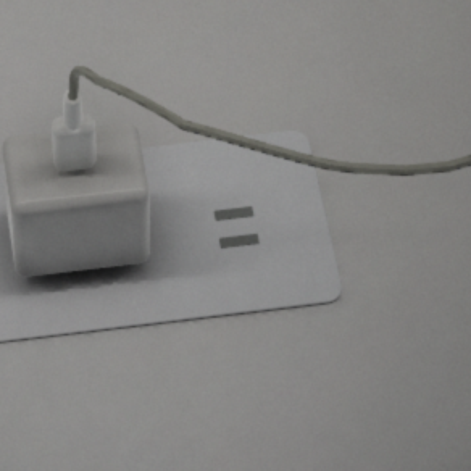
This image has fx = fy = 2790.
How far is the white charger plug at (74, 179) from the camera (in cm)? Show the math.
True size ≈ 3.6 cm
Opposite edges: (4, 188), (145, 172)
Size in pixels = sqrt((145 - 4)^2 + (188 - 172)^2) = 142 px
Depth = focal length * true size / size in pixels = 2790 * 3.6 / 142 = 70.7 cm
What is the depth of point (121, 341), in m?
0.73
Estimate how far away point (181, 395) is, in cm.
71.9
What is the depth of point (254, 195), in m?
0.75
